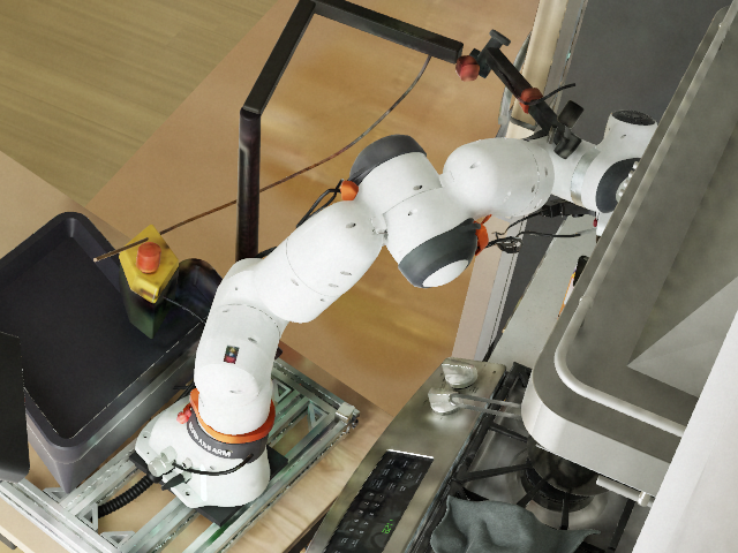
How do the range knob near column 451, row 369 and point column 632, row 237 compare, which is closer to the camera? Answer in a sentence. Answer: The closer one is point column 632, row 237.
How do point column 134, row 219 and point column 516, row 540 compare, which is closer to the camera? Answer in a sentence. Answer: The closer one is point column 516, row 540.
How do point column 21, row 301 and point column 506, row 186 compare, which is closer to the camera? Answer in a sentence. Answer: The closer one is point column 506, row 186.
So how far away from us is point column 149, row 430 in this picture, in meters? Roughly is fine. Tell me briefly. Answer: Roughly 2.4 m from the viewpoint.
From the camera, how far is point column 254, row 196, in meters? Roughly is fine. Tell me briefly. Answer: Maybe 2.5 m.
